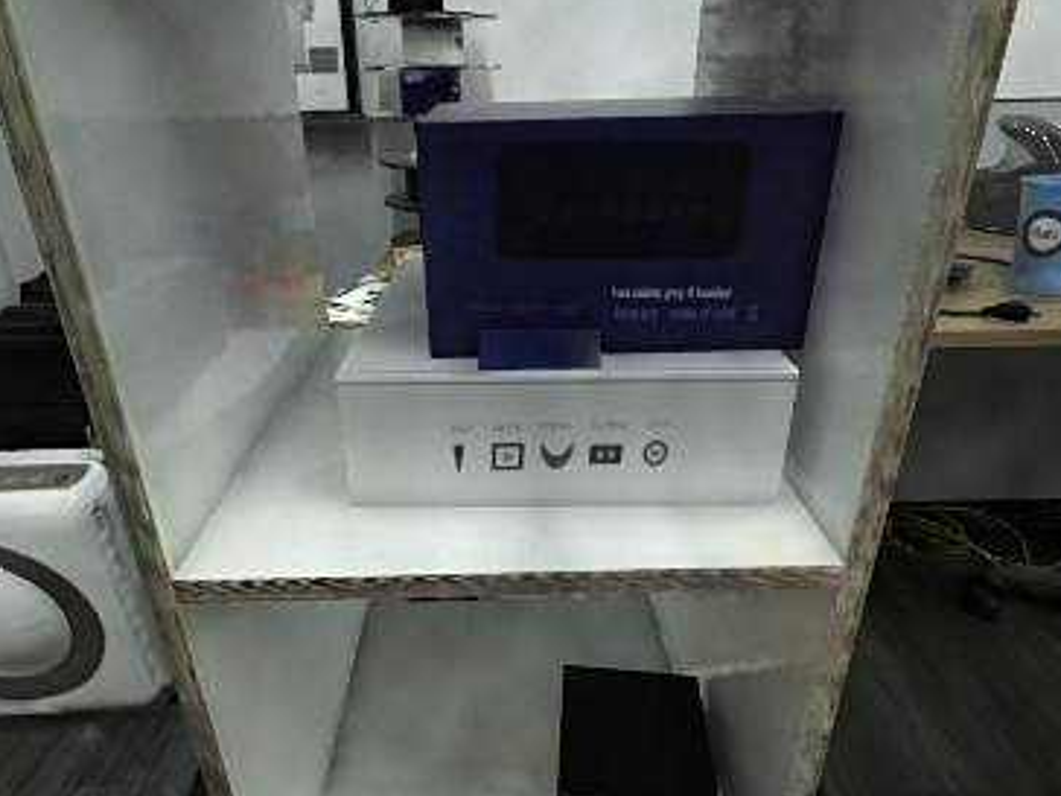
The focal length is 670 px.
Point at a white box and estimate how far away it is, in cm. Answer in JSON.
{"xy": [412, 421], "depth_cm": 30.6}
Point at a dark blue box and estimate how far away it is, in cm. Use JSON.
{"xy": [613, 258], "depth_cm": 29.5}
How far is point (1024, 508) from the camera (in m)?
1.582
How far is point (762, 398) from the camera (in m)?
0.297
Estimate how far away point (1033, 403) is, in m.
1.486
